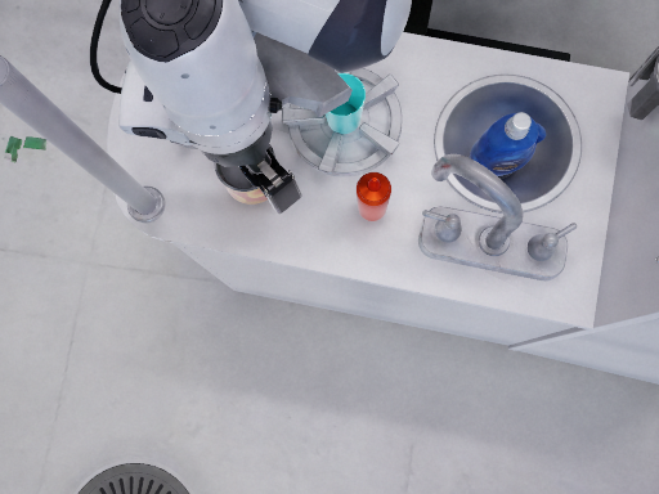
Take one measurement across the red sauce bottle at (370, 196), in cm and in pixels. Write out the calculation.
Physical size ≈ 3.3 cm
Endpoints: (356, 196), (389, 196)
Size in the image = 389 − 356 = 33 px
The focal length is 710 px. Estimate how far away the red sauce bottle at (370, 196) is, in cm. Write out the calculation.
Distance = focal length × physical size / size in the image = 710 × 3.3 / 33 = 71.0 cm
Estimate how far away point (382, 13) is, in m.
0.492
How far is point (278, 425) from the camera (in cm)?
118.9
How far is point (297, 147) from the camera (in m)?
0.801
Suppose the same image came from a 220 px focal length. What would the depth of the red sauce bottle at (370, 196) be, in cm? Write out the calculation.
Distance = focal length × physical size / size in the image = 220 × 3.3 / 33 = 22.0 cm
